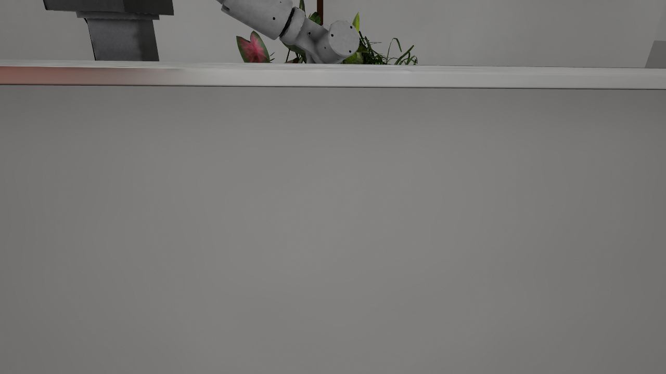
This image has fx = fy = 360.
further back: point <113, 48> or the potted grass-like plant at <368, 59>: The potted grass-like plant at <368, 59>.
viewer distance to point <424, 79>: 46.2 centimetres.
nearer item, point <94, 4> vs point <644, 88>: Point <644, 88>.
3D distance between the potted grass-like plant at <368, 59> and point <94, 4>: 82.4 centimetres.
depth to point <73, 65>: 44.7 centimetres.
